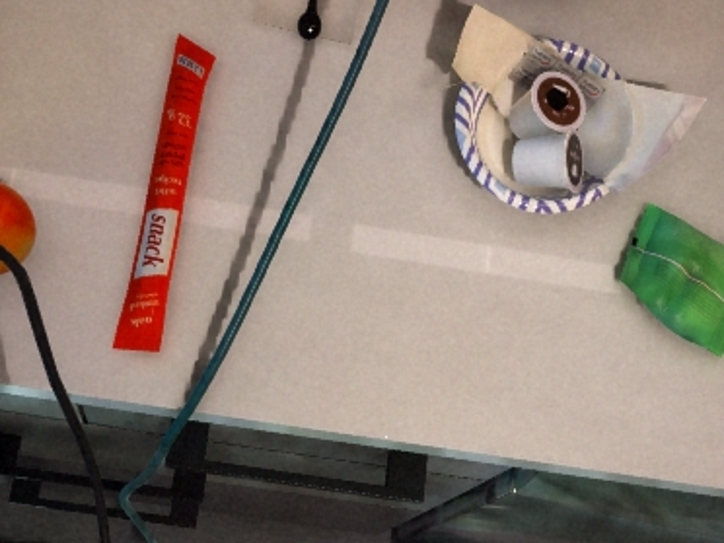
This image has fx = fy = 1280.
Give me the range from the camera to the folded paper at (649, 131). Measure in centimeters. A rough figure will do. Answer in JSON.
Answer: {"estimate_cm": 102}
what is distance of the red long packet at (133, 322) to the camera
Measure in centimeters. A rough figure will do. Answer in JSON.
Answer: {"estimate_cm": 96}
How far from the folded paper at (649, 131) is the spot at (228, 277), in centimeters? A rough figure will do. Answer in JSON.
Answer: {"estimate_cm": 35}
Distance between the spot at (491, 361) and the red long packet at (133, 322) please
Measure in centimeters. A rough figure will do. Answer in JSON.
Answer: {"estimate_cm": 28}
